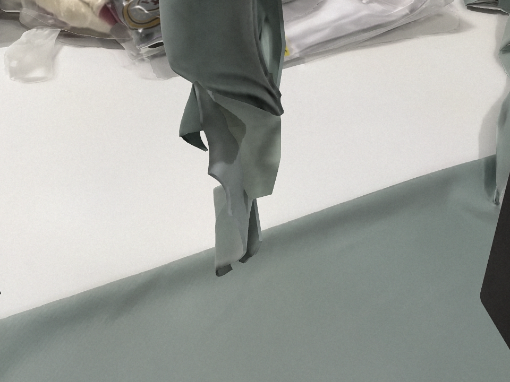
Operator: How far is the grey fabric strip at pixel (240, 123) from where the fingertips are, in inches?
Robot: 1.8 in
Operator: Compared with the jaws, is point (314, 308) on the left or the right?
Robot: Right
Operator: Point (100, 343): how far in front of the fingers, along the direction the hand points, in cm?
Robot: 18.3 cm
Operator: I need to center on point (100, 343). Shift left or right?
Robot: Left
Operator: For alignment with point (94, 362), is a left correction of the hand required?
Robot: Yes
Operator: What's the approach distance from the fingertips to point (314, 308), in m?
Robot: 0.204 m
